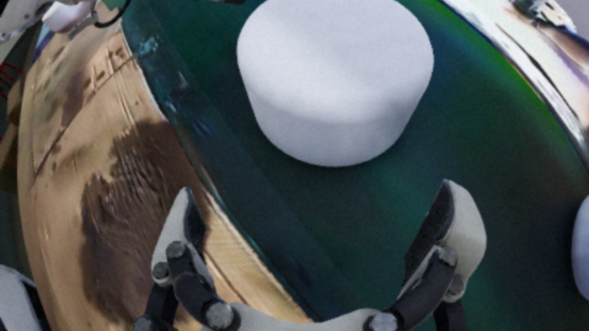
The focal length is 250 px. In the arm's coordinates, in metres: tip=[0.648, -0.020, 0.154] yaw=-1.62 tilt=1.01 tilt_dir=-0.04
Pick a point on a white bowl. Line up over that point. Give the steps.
White bowl: pixel (320, 41)
Where the gripper would land: (314, 203)
Gap right in the picture ≈ 0.002 m
Gap up in the picture ≈ 0.095 m
Picture right, in the arm's axes = (cos(yaw), sin(yaw)) = (cos(-1.62), sin(-1.62)) = (-0.049, -0.999)
Picture up, in the arm's axes = (-sin(yaw), cos(yaw)) = (0.999, -0.049)
Move = gap right × picture right + gap up × picture up = 0.002 × (-0.049, -0.999) + 0.095 × (0.999, -0.049) = (0.095, -0.007) m
Goal = tip + move = (0.648, -0.020) + (0.095, -0.007) = (0.743, -0.027) m
Distance to move = √(0.095² + (-0.007)²) = 0.095 m
Lined up before moving (within 0.02 m)? 0.095 ≥ 0.02, so no
